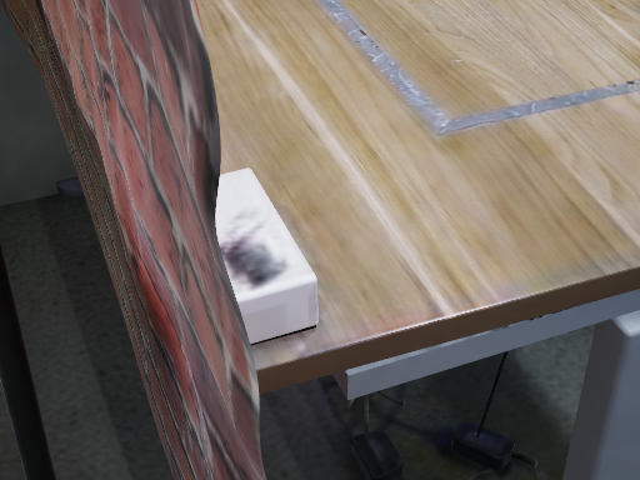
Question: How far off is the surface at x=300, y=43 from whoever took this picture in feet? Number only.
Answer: 3.5

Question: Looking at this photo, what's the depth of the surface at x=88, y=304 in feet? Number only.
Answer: 6.8

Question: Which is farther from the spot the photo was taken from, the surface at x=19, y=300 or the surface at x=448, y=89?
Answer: surface at x=19, y=300

